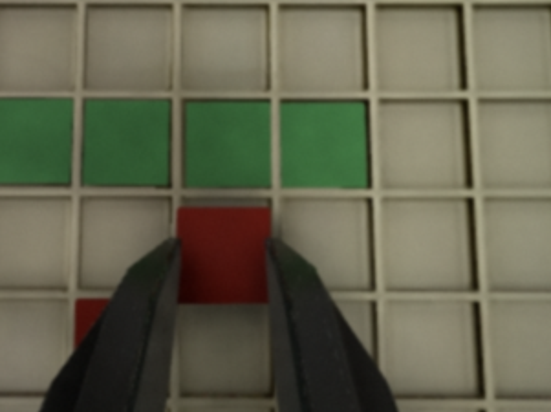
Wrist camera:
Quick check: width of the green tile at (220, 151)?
1.0 inches
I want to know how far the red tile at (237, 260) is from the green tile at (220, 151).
1.2 inches
